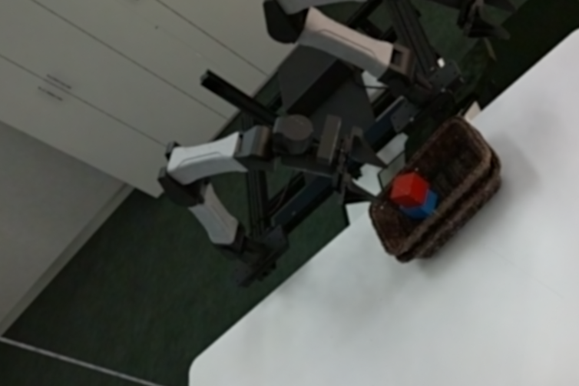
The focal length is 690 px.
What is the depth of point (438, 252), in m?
1.465
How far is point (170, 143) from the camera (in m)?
1.461
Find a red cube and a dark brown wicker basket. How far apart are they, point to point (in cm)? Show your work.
Red cube: pixel (402, 199), depth ~ 139.8 cm
Dark brown wicker basket: pixel (456, 221), depth ~ 141.1 cm
Difference in the image plane ~ 11.9 cm
Depth difference = 141.1 - 139.8 = 1.3 cm
Distance = sqrt(difference in the image plane**2 + depth difference**2) = sqrt(11.9**2 + 1.3**2) = 12.0 cm
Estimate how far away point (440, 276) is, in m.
1.430
